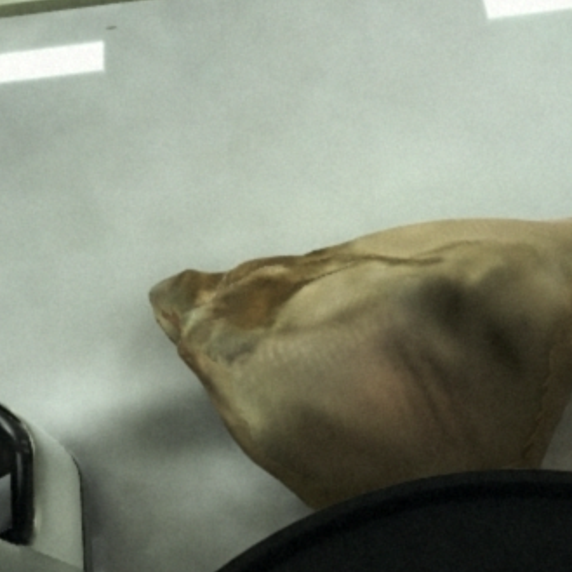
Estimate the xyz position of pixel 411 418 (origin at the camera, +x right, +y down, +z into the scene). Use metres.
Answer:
(0.039, 0.042, 0.238)

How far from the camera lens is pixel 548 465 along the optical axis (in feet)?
0.928

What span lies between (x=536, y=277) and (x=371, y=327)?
0.059 metres

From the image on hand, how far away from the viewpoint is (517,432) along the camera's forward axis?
23.7cm

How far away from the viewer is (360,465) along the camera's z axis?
0.246 metres

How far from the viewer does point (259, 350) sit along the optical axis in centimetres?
25.8

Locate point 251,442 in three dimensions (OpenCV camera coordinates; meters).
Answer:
(-0.012, 0.054, 0.263)

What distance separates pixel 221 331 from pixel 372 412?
0.062 metres

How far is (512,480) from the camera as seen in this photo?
121 mm

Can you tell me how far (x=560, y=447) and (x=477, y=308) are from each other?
8.5 centimetres

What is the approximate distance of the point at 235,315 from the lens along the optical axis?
0.277 meters

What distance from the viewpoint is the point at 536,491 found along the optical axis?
120 mm

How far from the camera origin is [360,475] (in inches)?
9.67

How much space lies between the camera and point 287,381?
0.835ft

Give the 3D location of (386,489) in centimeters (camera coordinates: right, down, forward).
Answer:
(1.6, 3.3, 12.3)
